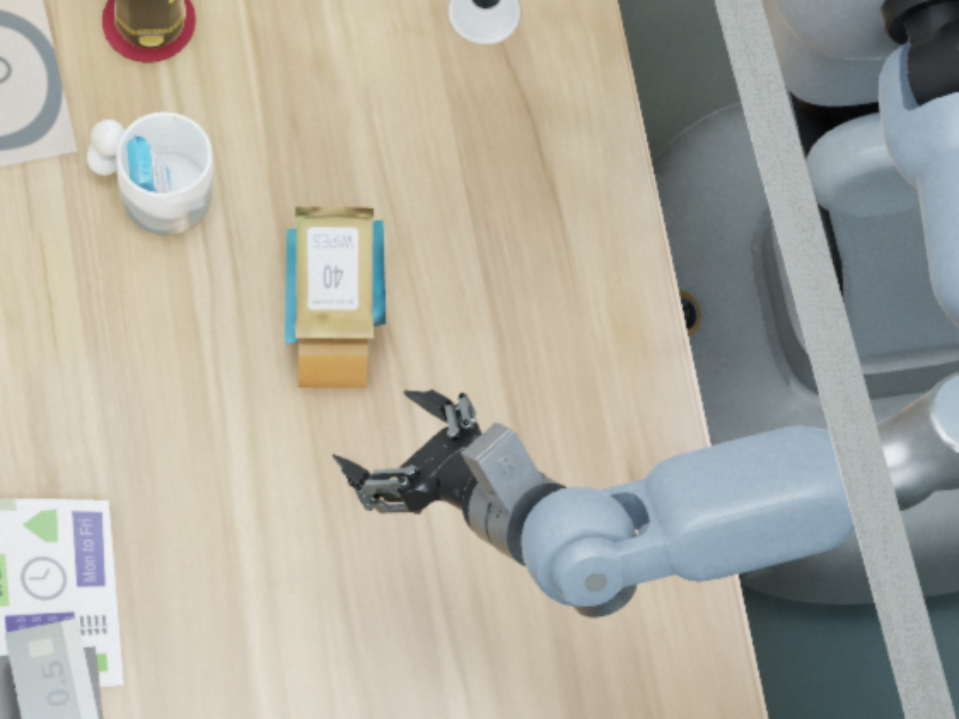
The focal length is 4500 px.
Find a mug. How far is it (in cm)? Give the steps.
Location: (174, 146)
Edge pixels: (150, 114), (150, 233)
Span in the image = 233 − 114 = 119 px
Physical span ≈ 11.9 cm
Depth = focal length × physical span ÷ span in the image = 4500 × 11.9 ÷ 119 = 450.0 cm
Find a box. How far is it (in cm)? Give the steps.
Location: (38, 668)
Edge pixels: (13, 683), (88, 668)
Span in the image = √((88 − 13)² + (683 − 668)²) = 76 px
Physical span ≈ 6.7 cm
Depth = focal length × physical span ÷ span in the image = 4500 × 6.7 ÷ 76 = 396.7 cm
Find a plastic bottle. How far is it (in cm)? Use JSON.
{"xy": [152, 0], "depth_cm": 431.7}
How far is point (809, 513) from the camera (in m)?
3.659
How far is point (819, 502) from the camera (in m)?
3.656
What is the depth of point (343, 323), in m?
4.167
